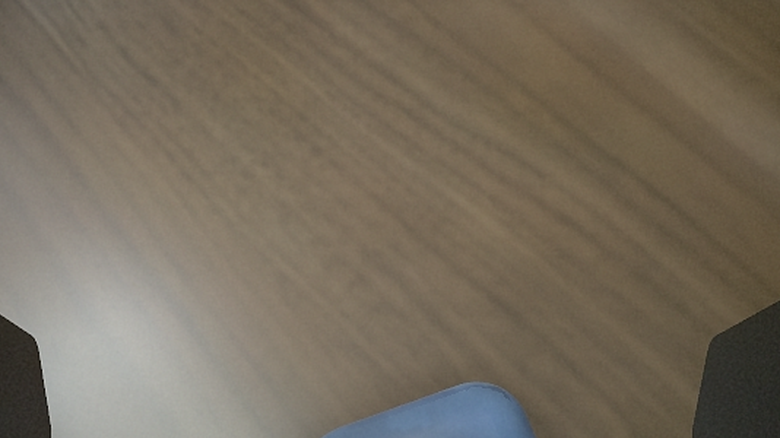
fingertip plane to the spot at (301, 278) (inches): 4.8
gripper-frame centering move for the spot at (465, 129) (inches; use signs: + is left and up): (-1.1, -0.9)
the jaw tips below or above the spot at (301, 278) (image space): below
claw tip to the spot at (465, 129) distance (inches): 6.0
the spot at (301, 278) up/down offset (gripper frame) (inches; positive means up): -1.9
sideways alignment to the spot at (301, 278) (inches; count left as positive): 0.5
